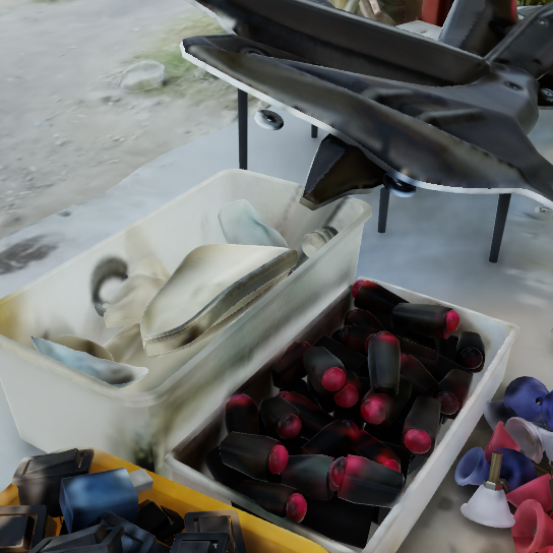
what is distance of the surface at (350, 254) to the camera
18.4 inches
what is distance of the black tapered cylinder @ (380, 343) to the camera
14.9 inches
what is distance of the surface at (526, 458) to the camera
14.5 inches
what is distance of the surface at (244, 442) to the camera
13.1 inches
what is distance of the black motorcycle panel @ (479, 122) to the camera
21.2 inches
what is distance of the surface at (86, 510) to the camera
11.0 inches
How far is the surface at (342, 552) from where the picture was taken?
11.5 inches
